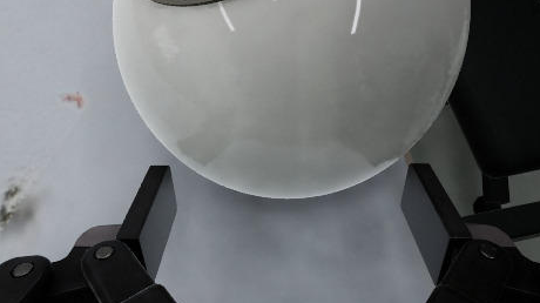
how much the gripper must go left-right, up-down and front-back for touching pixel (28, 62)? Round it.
0.13 m left; 0.02 m up; 0.06 m forward.

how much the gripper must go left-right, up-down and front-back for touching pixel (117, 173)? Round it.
0.07 m left; 0.01 m down; 0.01 m forward.

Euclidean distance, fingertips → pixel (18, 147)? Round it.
Approx. 0.12 m.

